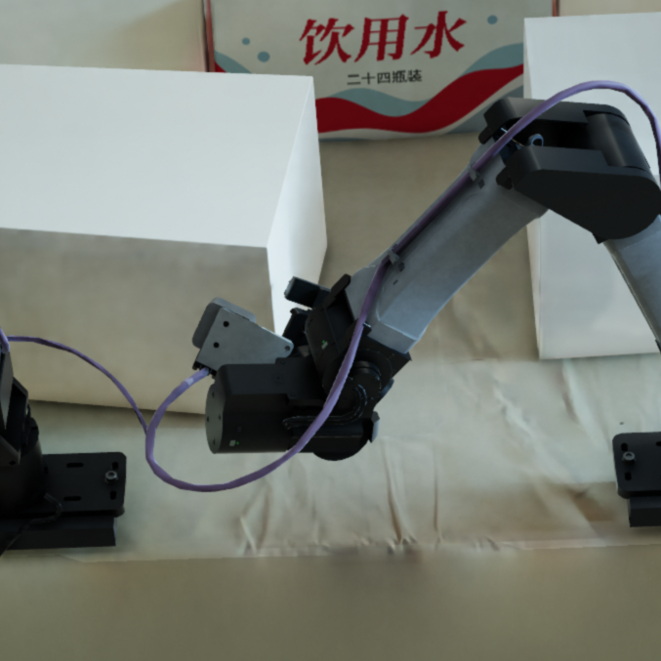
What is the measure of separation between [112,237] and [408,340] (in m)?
0.339

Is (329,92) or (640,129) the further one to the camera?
(329,92)

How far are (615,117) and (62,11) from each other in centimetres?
75.2

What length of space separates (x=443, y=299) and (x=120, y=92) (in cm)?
49.8

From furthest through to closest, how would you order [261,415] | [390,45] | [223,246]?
[390,45] > [223,246] > [261,415]

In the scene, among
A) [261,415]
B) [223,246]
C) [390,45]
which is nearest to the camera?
[261,415]

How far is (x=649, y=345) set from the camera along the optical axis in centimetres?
274.9

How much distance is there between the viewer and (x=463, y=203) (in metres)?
2.317

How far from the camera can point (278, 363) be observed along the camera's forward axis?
2.424 meters

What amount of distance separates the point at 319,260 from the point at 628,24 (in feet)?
1.191

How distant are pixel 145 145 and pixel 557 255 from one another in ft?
1.235

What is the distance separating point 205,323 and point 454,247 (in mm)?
271

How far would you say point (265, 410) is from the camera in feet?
7.894

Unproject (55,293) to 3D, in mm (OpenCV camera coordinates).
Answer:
(-241, -32, 2644)

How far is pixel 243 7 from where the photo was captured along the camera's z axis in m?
2.902

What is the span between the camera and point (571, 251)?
8.748 feet

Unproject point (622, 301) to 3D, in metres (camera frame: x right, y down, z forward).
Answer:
(0.262, -0.026, 2.710)

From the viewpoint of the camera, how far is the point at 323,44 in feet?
9.604

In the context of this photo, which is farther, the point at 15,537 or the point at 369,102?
the point at 369,102

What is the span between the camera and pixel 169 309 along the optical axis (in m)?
2.635

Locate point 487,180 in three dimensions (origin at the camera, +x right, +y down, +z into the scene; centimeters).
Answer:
(12.0, -11.5, 230.2)

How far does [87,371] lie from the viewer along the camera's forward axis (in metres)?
2.705

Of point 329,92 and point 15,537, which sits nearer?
point 15,537
